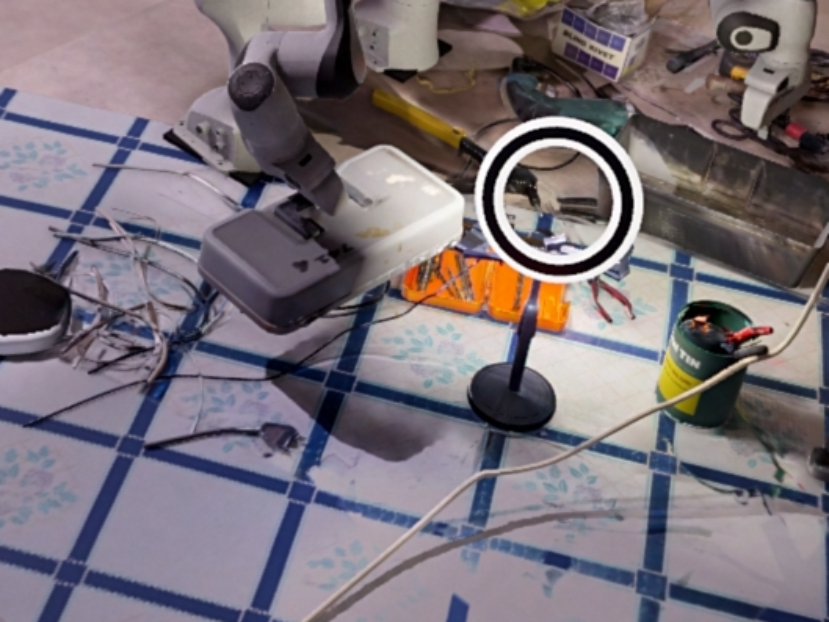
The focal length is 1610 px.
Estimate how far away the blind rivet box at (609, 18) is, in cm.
318.2
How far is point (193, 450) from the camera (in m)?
2.291
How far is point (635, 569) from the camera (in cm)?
219.4
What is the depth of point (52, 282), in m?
2.498
